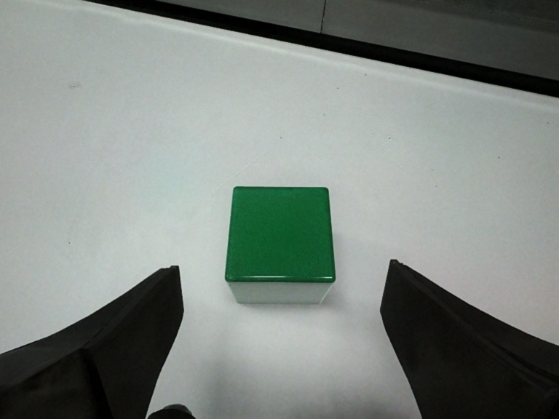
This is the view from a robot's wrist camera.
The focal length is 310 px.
Where's the surface at 293,228 relative to you, gripper frame, all three ways? In cm, please.
1 centimetre right / 1 centimetre up / 3 centimetres forward
I need to know whether the surface at 262,257 is less than 3 centimetres from the hand's fingertips. Reply YES or NO.
YES
How far must I push the gripper forward so the fingertips line up with the surface at 292,294? In cm, please.
2 centimetres
